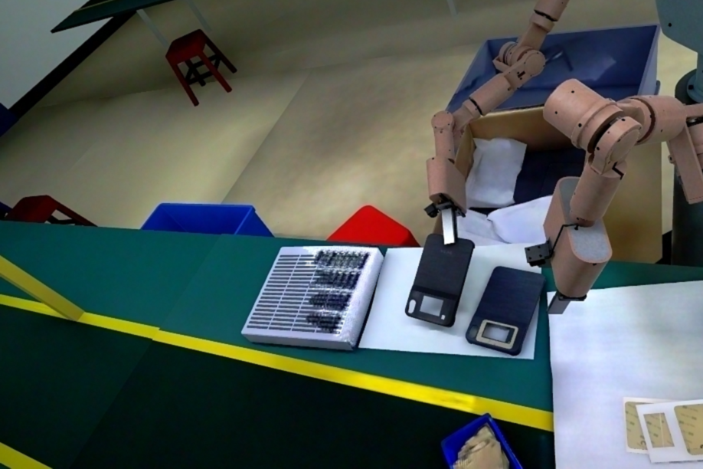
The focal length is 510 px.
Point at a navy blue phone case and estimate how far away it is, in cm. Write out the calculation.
Position in the image: (508, 290)
Endpoints: (481, 300), (532, 318)
Apparent size = √((532 − 481)² + (318 − 300)²) = 54 px
True size ≈ 12.1 cm
Depth = focal length × true size / apparent size = 510 × 12.1 / 54 = 114.3 cm
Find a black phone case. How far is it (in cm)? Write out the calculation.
Position in the image: (451, 264)
Endpoints: (428, 321), (449, 244)
Apparent size = √((449 − 428)² + (321 − 244)²) = 80 px
True size ≈ 18.2 cm
Depth = focal length × true size / apparent size = 510 × 18.2 / 80 = 116.0 cm
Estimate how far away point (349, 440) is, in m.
1.061
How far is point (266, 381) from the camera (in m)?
1.239
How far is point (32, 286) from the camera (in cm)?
155.7
